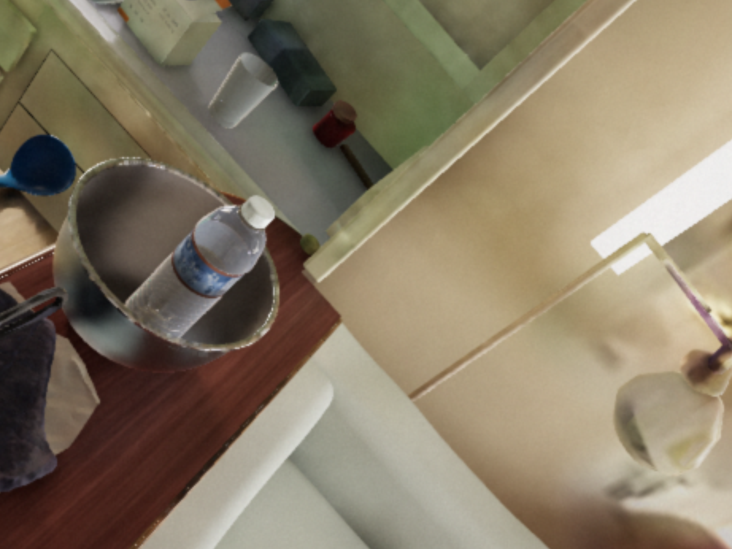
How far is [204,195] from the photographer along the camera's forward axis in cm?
78.9

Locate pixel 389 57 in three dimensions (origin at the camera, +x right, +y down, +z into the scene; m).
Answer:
(0.053, -0.482, 1.690)

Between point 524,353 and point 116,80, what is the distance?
117.6cm

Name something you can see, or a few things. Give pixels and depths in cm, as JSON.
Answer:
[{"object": "clear plastic water bottle", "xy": [202, 253], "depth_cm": 67.9}, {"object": "dark box", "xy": [281, 54], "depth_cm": 162.9}]

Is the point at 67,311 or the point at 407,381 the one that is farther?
the point at 407,381

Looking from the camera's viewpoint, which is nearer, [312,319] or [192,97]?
[312,319]

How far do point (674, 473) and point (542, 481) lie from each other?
49.6 cm

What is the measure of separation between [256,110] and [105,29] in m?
0.321

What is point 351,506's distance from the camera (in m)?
1.699

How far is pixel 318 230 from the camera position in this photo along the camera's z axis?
1.422m

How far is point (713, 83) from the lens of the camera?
5.122 feet

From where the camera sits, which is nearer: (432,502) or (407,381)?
(432,502)

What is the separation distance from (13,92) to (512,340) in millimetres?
1269

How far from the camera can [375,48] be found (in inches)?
66.69

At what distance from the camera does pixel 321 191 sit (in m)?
1.513

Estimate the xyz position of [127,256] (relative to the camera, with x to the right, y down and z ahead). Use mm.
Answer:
(-248, -19, 798)

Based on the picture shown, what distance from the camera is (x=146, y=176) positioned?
75.6 cm

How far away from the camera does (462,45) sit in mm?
1334
